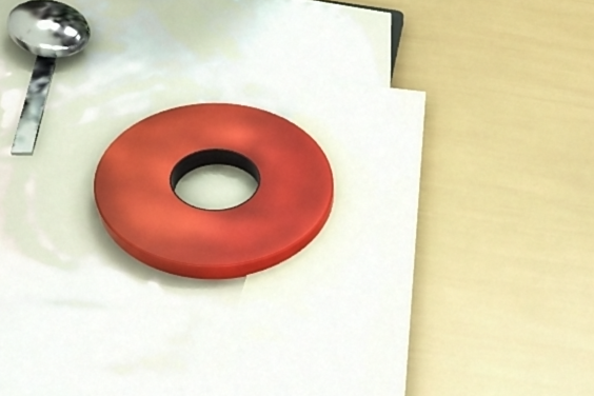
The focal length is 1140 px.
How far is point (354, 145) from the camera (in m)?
0.51
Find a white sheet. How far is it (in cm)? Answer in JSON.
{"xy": [323, 379], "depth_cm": 43.0}
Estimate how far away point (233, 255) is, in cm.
45.7
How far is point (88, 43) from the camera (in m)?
0.55
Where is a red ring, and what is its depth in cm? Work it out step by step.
Pixel: (239, 133)
Opposite edges: (93, 191), (333, 191)
Size in pixels = 333 - 93 = 240 px
Actual size ≈ 9.8 cm
Distance = focal length * actual size / size in pixels = 1140 * 9.8 / 240 = 46.5 cm
